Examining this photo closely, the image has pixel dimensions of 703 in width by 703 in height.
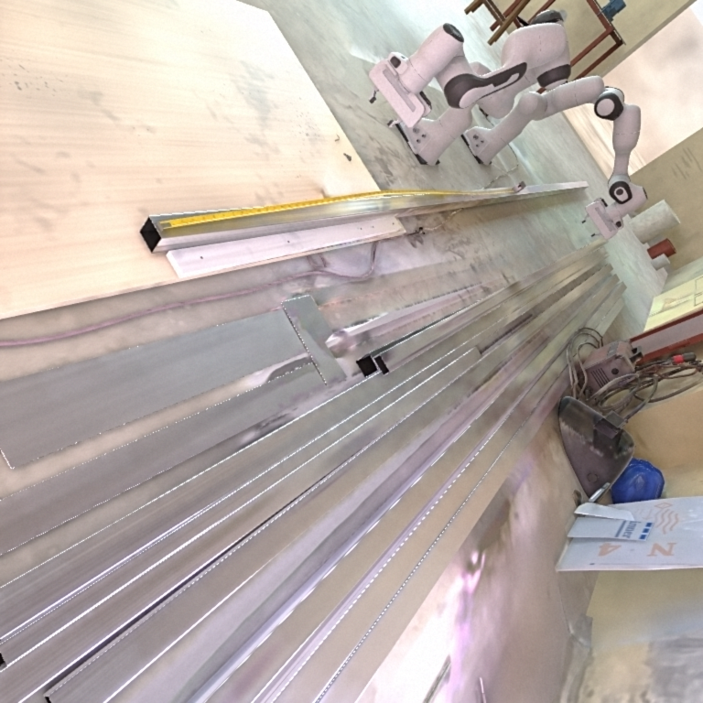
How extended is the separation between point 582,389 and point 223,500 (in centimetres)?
162.5

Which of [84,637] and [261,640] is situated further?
[261,640]

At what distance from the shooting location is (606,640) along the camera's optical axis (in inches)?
47.82

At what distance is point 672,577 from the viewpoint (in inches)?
51.04

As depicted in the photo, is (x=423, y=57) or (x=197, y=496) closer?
(x=197, y=496)

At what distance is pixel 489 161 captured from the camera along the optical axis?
254.1 cm

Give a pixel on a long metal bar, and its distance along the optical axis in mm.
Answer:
[178,608], 670 mm

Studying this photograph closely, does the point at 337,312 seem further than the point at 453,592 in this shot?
Yes

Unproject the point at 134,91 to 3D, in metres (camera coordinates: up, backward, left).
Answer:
(0.576, -1.073, 0.482)

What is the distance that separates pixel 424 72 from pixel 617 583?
155.0 cm

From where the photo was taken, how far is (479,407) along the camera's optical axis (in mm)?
1459

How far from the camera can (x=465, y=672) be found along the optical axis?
980mm

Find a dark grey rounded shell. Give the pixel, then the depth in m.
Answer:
(600, 462), 1.631 m

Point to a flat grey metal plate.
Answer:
(58, 408)

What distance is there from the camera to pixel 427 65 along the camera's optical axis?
1328mm

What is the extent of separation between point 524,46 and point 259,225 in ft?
3.186

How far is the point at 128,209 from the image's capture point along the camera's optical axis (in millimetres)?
923

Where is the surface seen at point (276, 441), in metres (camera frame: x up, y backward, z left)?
(-0.162, -0.867, 0.134)

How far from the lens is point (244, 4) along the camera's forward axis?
5.209ft

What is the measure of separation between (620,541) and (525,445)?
1.186 ft
